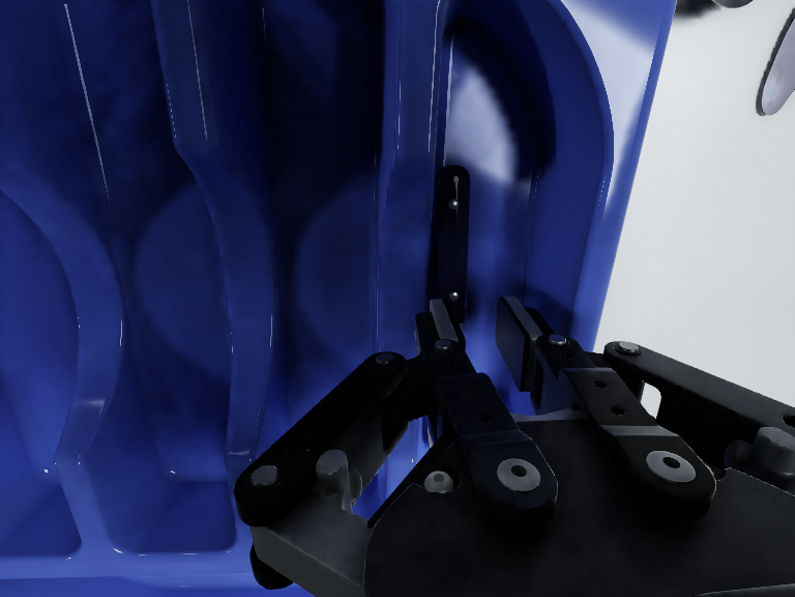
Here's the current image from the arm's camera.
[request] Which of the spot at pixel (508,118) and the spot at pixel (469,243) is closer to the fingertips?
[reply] the spot at pixel (469,243)
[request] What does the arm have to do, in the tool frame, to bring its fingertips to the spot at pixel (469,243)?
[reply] 2 mm right, 26 mm up, 24 mm forward
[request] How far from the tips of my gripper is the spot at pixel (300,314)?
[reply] 79 mm
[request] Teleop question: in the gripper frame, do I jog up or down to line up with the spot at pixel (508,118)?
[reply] up
